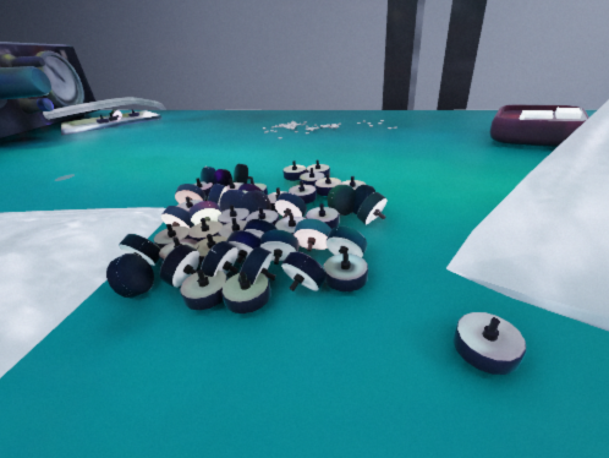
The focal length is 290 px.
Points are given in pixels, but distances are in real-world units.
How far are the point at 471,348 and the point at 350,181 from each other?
0.207 ft

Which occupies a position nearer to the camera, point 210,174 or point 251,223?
point 251,223

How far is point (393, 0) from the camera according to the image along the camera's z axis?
1.494 feet

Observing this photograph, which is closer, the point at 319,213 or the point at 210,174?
the point at 319,213

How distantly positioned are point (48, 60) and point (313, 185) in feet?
0.971

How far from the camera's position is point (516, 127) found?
11.7 cm

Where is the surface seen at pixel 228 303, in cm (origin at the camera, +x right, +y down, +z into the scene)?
(-1.3, 1.3, 5.1)

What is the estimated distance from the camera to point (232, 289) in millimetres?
54

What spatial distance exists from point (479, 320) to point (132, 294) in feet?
0.201

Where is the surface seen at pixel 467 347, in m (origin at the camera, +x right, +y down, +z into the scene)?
(0.022, 0.016, 0.039)

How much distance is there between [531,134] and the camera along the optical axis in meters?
0.116

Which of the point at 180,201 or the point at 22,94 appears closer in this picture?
the point at 180,201

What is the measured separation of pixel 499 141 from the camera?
0.409ft

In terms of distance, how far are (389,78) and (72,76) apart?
44.3 centimetres

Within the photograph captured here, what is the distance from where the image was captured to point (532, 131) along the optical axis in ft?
0.377

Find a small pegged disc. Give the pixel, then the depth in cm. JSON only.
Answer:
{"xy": [296, 267], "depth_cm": 5.2}

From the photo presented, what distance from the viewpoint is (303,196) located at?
0.087 metres

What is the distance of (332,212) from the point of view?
0.076 metres

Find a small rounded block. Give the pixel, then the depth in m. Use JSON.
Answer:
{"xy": [537, 126], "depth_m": 0.114}
